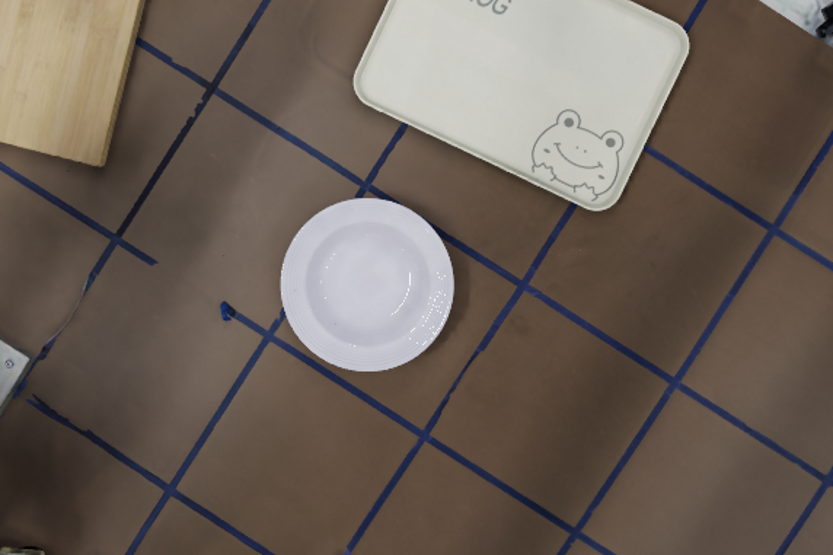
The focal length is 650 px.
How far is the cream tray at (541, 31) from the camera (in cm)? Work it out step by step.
Real span ~ 38.2 cm
Opposite edges: (388, 0), (653, 126)
Span in the image = sqrt((653 - 388)**2 + (126 - 0)**2) = 293 px
Distance from the camera = focal length * real span / span in the image = 650 * 38.2 / 293 = 84.7 cm
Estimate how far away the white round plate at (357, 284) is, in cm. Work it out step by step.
Real span ~ 22.0 cm
Opposite edges: (367, 198), (367, 371)
Span in the image = 371 - 198 = 173 px
Distance from the camera = focal length * real span / span in the image = 650 * 22.0 / 173 = 82.7 cm
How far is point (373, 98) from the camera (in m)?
0.85
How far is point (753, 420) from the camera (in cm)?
85.4
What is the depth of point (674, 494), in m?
0.86
